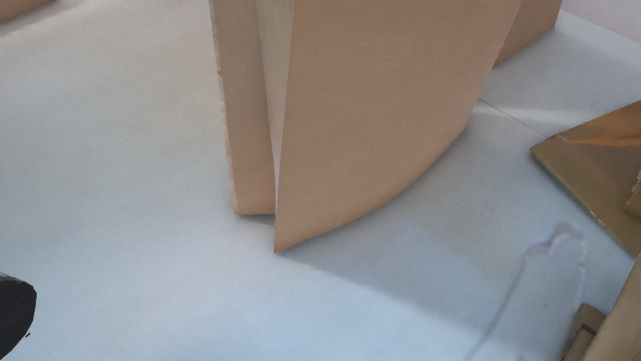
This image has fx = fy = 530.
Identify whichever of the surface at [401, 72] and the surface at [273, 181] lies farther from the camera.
The surface at [273, 181] is the farther one.
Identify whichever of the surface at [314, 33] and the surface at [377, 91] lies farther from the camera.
The surface at [377, 91] is the farther one.
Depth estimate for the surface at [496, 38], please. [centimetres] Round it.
Roughly 38 centimetres from the viewpoint.
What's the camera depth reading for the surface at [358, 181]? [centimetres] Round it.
Maybe 37 centimetres.
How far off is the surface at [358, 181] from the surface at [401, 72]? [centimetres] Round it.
About 9 centimetres, straight-line.
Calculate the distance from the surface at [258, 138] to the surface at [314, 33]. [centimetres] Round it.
12 centimetres or so.
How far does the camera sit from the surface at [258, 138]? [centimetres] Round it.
The depth is 34 centimetres.
